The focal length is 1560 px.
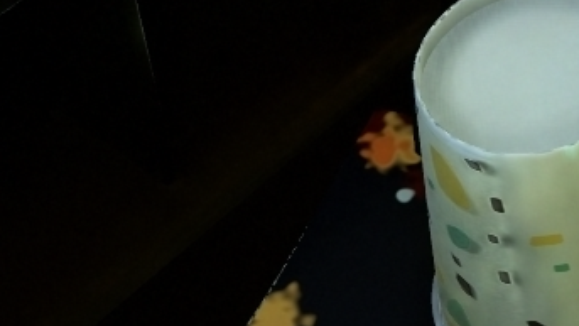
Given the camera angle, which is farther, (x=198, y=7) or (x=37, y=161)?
(x=198, y=7)

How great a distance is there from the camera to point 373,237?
0.51 metres

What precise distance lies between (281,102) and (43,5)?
0.10 metres

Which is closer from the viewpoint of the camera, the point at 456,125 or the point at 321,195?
the point at 456,125

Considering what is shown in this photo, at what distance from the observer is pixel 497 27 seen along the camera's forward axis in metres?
0.41

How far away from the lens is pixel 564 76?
15.35 inches

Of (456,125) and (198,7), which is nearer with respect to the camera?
(456,125)

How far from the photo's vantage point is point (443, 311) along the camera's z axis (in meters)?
0.47

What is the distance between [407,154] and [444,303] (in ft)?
0.29

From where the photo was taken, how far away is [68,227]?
1.922 feet

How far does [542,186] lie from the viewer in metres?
0.38

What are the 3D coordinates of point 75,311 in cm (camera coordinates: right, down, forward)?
(-7.6, 5.3, 56.0)

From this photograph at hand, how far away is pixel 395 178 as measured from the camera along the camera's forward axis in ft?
1.72

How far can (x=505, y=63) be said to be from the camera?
1.304 feet

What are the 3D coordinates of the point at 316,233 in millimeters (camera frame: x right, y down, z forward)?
(9, 23, 513)

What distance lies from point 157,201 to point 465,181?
0.22 metres

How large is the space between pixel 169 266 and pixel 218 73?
9.4 cm
